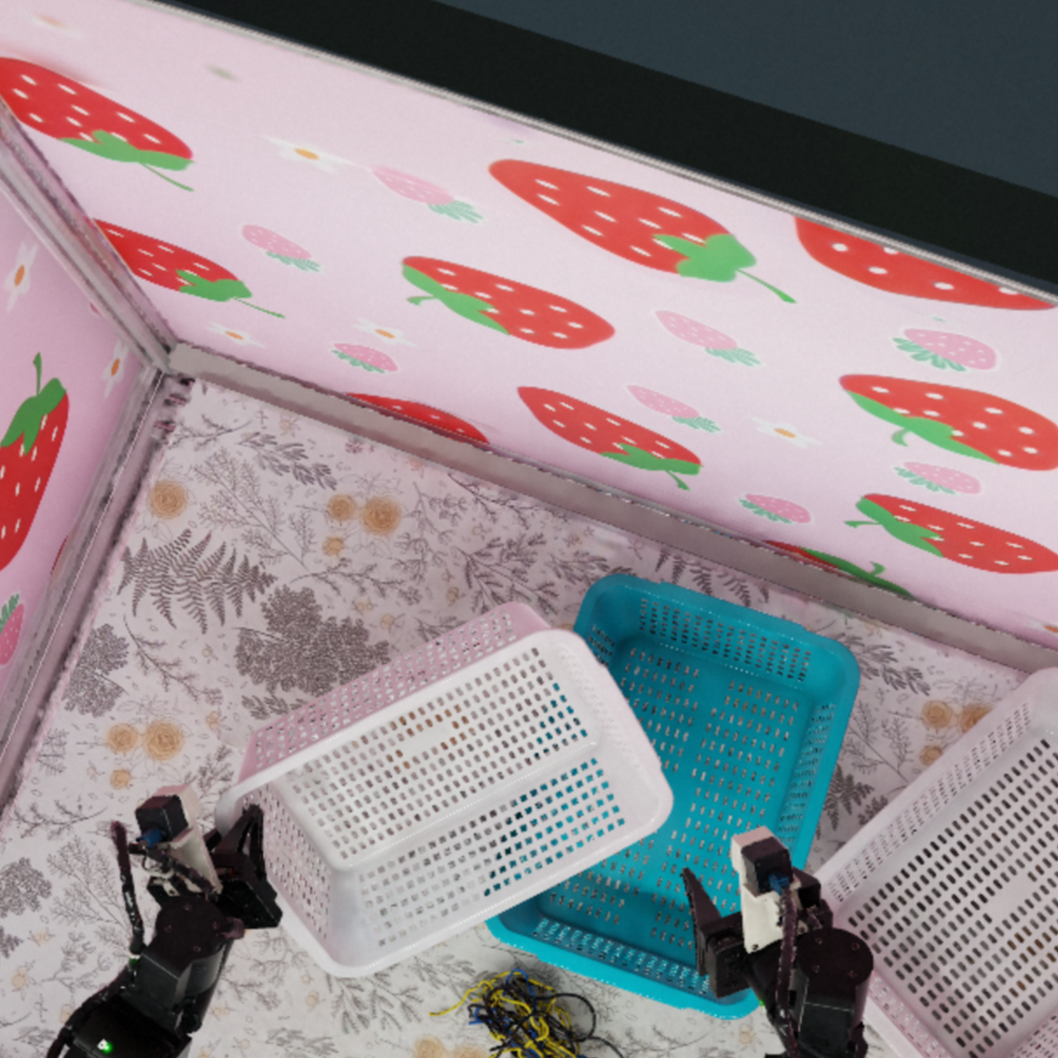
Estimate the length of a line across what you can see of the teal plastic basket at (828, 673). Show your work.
True size ≈ 36.1 cm
Edge pixels: (616, 986), (733, 603)
Size in the image = √((733 - 616)² + (986 - 603)²) = 400 px
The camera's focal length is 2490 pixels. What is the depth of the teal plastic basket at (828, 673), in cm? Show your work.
Depth = focal length × true size / size in the image = 2490 × 36.1 / 400 = 224.7 cm
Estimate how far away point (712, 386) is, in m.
1.980
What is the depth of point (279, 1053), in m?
2.327
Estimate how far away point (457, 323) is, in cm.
209.4
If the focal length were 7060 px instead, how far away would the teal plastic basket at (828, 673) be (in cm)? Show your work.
Depth = focal length × true size / size in the image = 7060 × 36.1 / 400 = 637.2 cm
